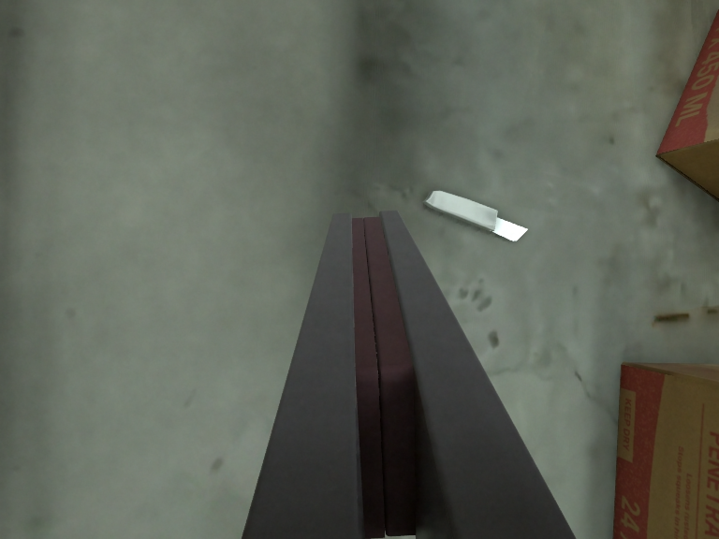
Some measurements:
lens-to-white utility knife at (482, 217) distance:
53.3cm.
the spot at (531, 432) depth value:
56.1cm.
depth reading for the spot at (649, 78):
60.4cm.
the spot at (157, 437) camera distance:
45.7cm.
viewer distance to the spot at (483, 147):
54.5cm.
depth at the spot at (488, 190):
54.7cm.
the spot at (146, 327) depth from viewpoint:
45.5cm.
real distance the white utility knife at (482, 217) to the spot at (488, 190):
3.4cm.
